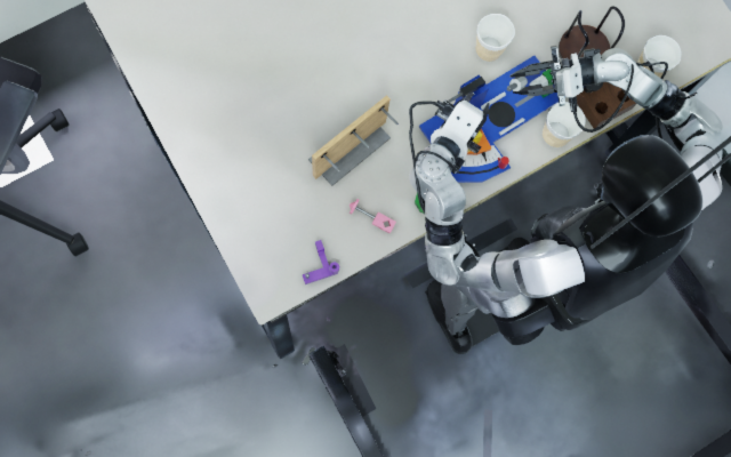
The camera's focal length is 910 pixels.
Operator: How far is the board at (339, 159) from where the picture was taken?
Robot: 1.74 m, roughly.
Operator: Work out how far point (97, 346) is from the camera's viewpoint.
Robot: Estimated at 2.41 m.
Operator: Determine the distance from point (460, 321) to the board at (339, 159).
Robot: Roughly 0.68 m in a straight line.
